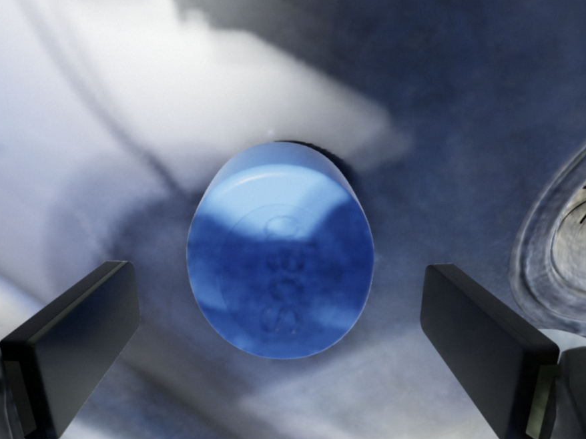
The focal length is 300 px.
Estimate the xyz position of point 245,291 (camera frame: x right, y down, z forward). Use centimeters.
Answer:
(-1.5, 2.2, 9.1)

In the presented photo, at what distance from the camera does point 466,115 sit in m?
0.095

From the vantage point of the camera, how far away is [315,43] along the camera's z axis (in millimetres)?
82

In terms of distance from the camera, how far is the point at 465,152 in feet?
0.332

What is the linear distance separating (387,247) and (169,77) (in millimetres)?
97

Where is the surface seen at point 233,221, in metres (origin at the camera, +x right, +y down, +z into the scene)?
(-0.015, 0.000, 0.075)

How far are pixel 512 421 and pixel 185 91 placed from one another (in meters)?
0.110

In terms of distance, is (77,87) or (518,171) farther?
(518,171)

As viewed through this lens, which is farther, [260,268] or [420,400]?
[420,400]

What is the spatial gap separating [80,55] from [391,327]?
15.8 centimetres

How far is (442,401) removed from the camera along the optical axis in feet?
0.580

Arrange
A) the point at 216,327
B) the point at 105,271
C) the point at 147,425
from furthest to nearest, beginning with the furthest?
the point at 147,425 > the point at 216,327 > the point at 105,271

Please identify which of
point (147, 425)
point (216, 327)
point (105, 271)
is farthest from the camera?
point (147, 425)

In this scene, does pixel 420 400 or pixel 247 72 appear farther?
pixel 420 400

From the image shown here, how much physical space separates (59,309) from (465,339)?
0.293 ft

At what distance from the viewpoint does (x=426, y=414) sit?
184mm

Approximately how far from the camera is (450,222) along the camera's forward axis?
0.378 ft

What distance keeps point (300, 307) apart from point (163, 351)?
0.303 ft

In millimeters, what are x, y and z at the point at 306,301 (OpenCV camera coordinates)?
(4, 26, 95)

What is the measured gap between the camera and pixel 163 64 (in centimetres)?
8.3

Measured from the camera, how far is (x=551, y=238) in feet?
0.416

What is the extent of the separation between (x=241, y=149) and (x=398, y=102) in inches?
2.02

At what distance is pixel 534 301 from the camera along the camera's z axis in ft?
0.471
